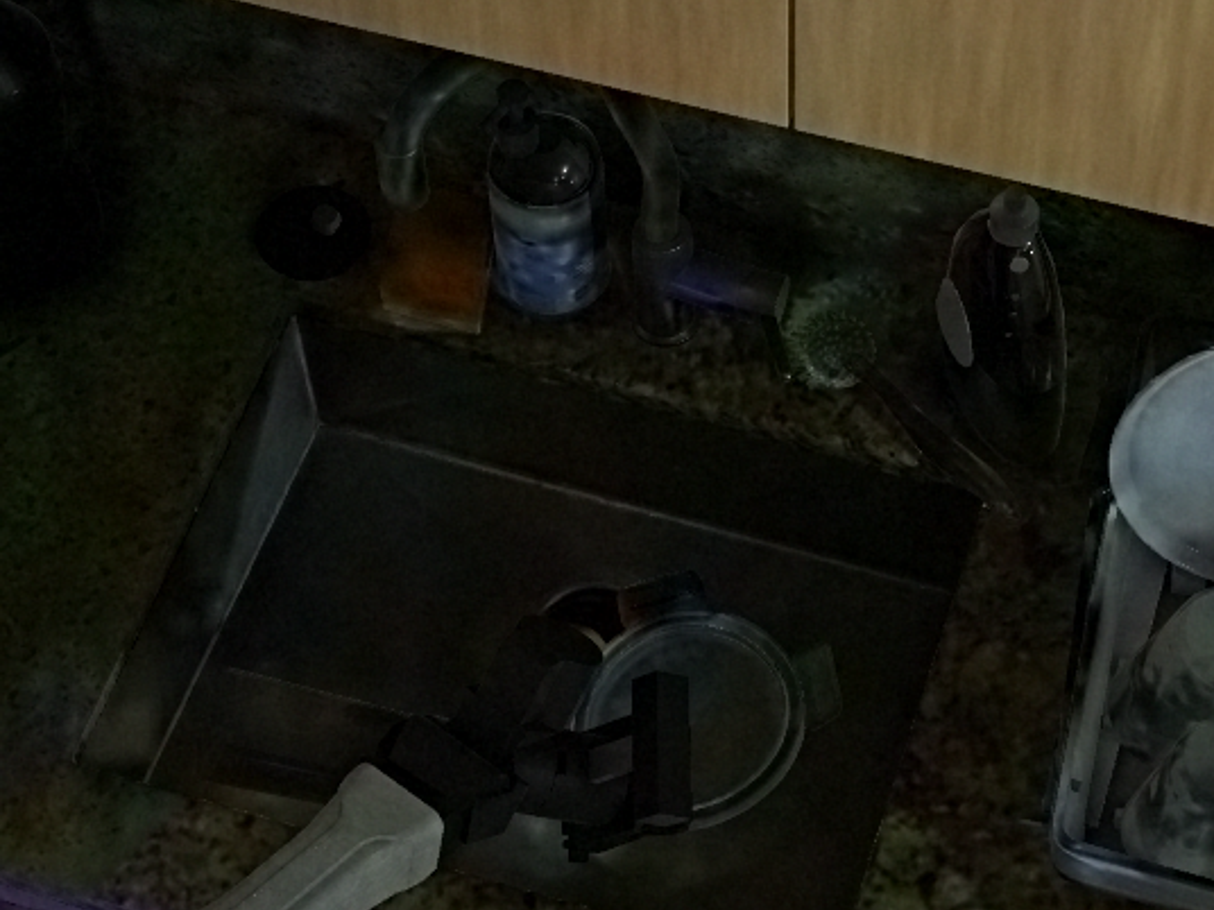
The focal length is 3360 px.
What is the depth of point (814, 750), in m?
2.384
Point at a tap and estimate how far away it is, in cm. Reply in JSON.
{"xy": [669, 306], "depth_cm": 235.2}
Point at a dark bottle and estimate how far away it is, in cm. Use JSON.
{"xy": [986, 327], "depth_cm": 221.9}
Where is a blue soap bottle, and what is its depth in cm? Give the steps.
Location: (562, 189)
Edge pixels: (491, 218), (606, 209)
Size in pixels = √((606 - 491)² + (218 - 209)²) = 115 px
True size ≈ 8.0 cm
Distance from the camera = focal length · true size / size in pixels = 3360 · 8.0 / 115 = 233.7 cm
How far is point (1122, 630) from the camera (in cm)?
223.2
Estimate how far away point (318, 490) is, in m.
2.492
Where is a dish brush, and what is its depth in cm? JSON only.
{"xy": [839, 342], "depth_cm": 235.2}
